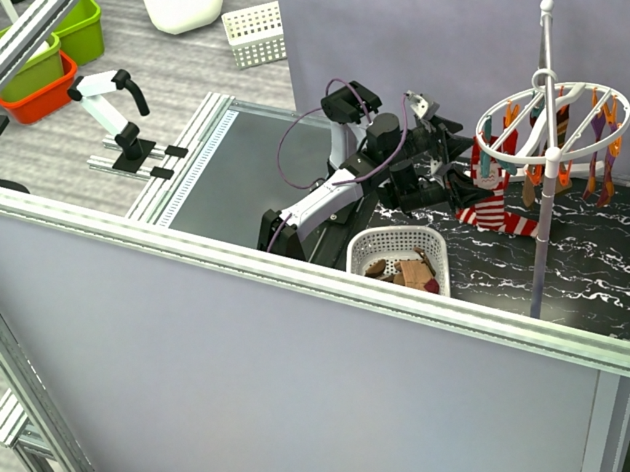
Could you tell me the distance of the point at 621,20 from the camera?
7.480 feet

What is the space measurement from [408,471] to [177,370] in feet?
1.388

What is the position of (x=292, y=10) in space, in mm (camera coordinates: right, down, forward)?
(-60, -609, 2641)

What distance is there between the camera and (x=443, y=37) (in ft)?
8.256

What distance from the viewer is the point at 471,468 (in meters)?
1.531

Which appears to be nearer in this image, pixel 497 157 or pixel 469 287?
pixel 497 157

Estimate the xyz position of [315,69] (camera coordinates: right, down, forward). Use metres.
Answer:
(0.001, -0.471, 2.775)

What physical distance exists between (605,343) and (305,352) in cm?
46.8

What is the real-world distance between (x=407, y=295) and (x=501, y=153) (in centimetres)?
89.7

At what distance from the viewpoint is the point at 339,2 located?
2560 mm

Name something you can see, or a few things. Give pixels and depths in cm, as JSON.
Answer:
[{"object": "white perforated basket", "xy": [442, 254], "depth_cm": 238.4}, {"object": "white oval hanger", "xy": [483, 147], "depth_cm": 211.7}, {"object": "purple striped sock", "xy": [609, 183], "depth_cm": 227.6}]

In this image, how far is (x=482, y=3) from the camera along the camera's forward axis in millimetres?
2391

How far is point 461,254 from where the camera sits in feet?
8.174

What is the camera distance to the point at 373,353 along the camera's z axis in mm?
1384

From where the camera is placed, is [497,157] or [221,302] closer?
[221,302]

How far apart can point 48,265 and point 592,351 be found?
0.857 m

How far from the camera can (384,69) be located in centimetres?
267.5
